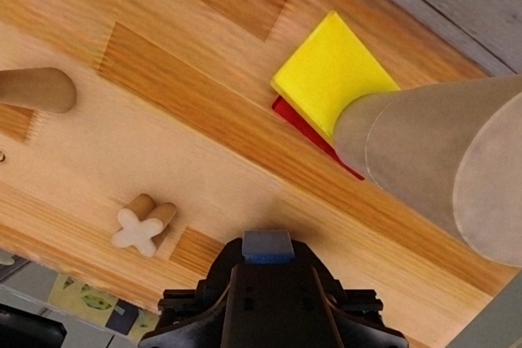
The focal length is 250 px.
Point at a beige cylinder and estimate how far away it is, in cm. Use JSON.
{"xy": [488, 172], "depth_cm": 3.4}
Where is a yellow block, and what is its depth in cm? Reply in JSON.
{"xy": [320, 70], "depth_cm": 8.5}
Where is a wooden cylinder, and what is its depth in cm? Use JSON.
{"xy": [353, 155], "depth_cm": 7.3}
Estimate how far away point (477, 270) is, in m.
0.178
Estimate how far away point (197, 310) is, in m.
0.111
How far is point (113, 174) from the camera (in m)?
0.157
